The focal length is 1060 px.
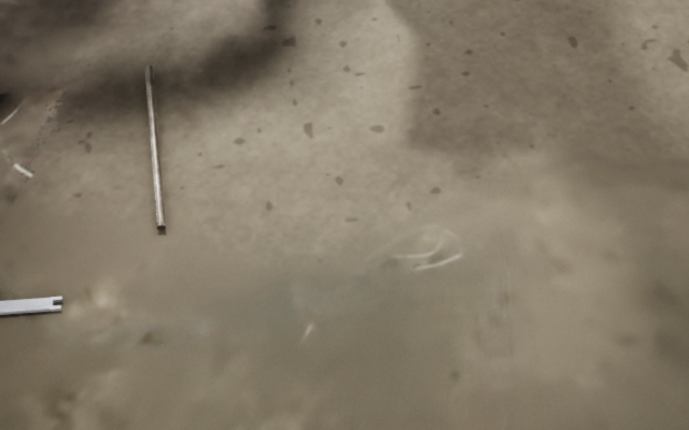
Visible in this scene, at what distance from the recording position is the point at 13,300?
85.0cm

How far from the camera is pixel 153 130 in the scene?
0.951 meters

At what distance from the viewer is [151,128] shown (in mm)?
953

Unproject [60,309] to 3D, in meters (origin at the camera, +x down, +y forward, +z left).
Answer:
(0.075, 0.844, 0.226)

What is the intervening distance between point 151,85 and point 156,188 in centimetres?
12.6

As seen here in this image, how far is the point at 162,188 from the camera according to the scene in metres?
0.912

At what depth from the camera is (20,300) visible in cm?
85.0

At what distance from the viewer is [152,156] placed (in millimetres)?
934

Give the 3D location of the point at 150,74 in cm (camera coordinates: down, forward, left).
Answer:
(-13.2, 99.5, 18.2)

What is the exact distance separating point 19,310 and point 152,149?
0.608 ft

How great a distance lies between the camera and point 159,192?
2.975ft

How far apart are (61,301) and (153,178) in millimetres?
136

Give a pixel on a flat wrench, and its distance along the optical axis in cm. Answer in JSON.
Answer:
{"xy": [43, 304], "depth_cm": 84.6}

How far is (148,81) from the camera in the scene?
3.249ft

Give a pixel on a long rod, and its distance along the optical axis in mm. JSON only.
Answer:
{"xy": [155, 156], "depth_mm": 932}

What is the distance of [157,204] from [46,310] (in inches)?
5.02
